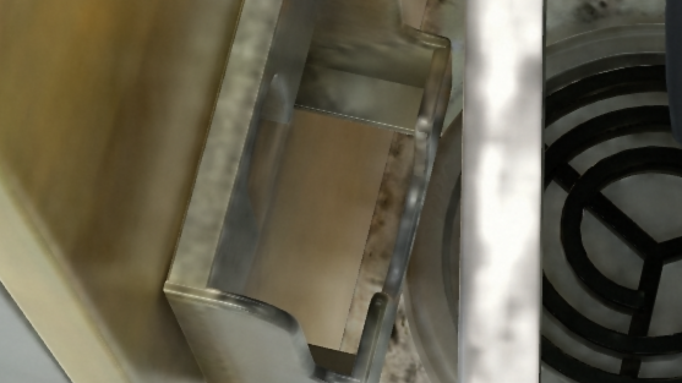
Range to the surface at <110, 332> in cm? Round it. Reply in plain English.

Seen from the camera, the surface at <110, 332> lies at a depth of 39 centimetres.

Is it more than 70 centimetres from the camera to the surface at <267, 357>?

No.

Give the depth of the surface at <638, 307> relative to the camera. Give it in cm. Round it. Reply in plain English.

From the lens, the surface at <638, 307> is about 69 centimetres away.

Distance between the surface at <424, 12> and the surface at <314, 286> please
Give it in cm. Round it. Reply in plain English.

The Euclidean distance from the surface at <424, 12> to the surface at <314, 286> measures 14 centimetres.

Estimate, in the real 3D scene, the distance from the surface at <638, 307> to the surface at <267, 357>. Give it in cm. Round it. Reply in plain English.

The surface at <267, 357> lies at a distance from the surface at <638, 307> of about 25 centimetres.

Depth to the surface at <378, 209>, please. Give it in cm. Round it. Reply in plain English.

The surface at <378, 209> sits 72 centimetres from the camera.

